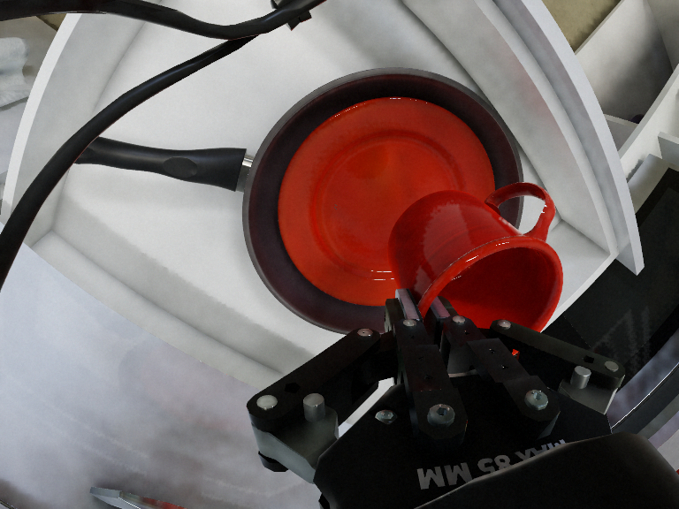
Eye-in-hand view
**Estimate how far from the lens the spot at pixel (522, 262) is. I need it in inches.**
The spot at pixel (522, 262) is at a depth of 7.0 inches.

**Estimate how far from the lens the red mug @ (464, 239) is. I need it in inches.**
The red mug @ (464, 239) is at a depth of 5.6 inches.

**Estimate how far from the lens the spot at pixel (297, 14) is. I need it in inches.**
The spot at pixel (297, 14) is at a depth of 3.4 inches.

